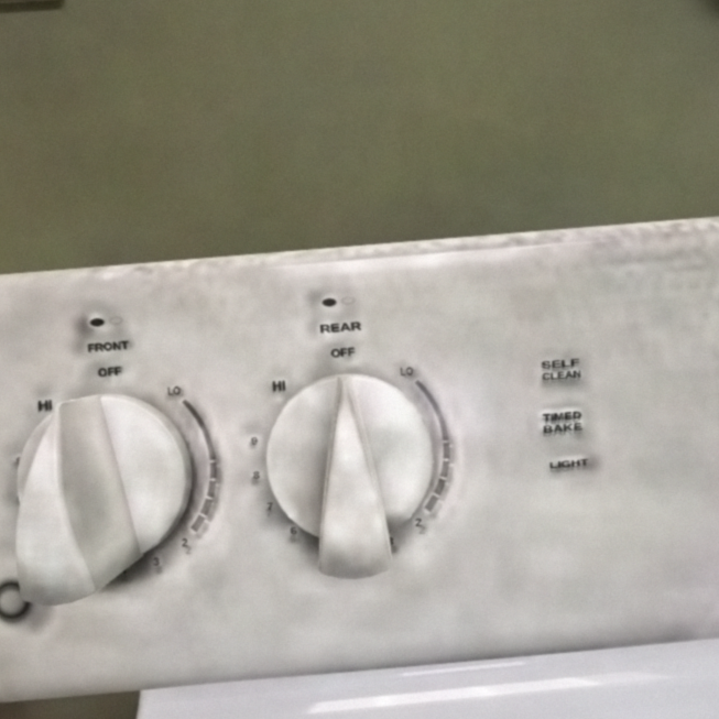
Please give distance of the stove knob @ (131,474) from point (316,500). I need it in mm. Return JSON.
=> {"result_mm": 54}
Please give distance of point (342,654) from point (47,260). I need it in mm. Return JSON.
=> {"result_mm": 263}
Please give distance of point (111,409) from point (580,159). I need it in mm. Return JSON.
=> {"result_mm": 272}
